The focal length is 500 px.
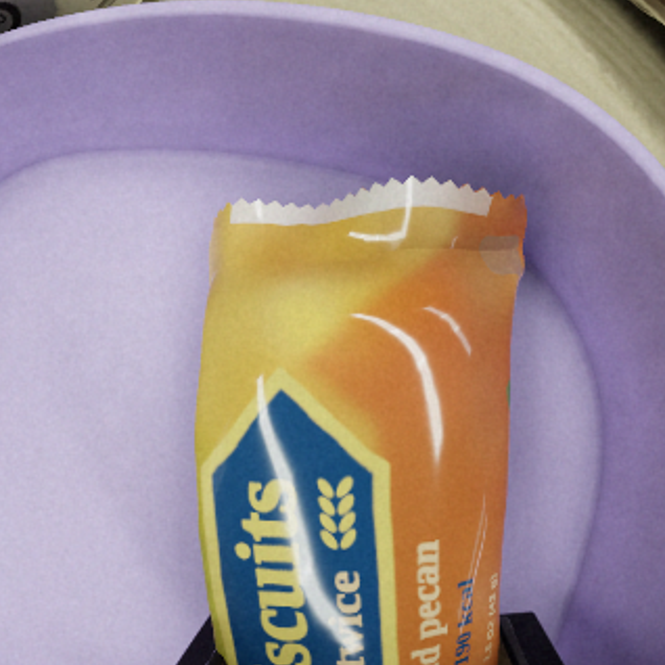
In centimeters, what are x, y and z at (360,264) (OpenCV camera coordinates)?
(0.3, -0.8, 6.2)

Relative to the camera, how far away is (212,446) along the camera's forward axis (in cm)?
5.8

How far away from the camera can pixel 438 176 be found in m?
0.076

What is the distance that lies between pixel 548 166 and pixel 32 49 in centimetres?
8.2

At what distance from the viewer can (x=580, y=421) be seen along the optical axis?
0.078m

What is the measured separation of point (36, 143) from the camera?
83 mm

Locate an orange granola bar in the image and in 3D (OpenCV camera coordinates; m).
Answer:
(316,318), at (-0.002, -0.002, 0.057)

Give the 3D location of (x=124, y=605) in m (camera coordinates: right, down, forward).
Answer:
(-0.043, 0.052, 0.083)

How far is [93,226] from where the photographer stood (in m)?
0.087

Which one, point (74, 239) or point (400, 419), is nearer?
point (400, 419)

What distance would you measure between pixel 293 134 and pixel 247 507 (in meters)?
0.056

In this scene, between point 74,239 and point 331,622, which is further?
point 74,239

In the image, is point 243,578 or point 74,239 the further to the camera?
point 74,239

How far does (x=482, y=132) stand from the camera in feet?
0.210

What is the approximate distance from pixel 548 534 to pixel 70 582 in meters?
0.096

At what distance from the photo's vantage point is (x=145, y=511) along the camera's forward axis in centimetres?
8.3

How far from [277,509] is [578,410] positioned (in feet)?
0.180

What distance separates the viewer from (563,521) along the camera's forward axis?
0.256 ft
